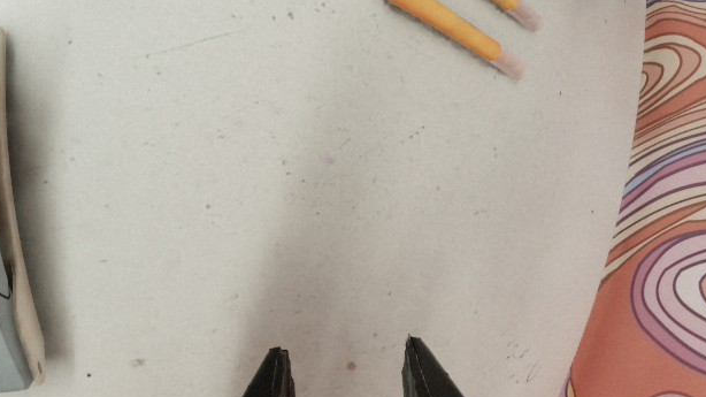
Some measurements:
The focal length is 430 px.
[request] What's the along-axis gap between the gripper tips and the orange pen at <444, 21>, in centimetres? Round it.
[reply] 19 centimetres
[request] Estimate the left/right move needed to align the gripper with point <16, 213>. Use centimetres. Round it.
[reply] 14 centimetres left
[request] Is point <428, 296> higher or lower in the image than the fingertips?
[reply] higher
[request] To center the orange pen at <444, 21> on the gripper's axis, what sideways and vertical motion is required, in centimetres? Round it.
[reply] 7 centimetres right, then 5 centimetres up
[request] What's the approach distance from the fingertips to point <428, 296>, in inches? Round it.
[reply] 6 inches
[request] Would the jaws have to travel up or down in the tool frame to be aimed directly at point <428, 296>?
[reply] down
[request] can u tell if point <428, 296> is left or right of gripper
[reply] right
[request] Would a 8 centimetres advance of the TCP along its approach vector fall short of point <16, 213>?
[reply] nope
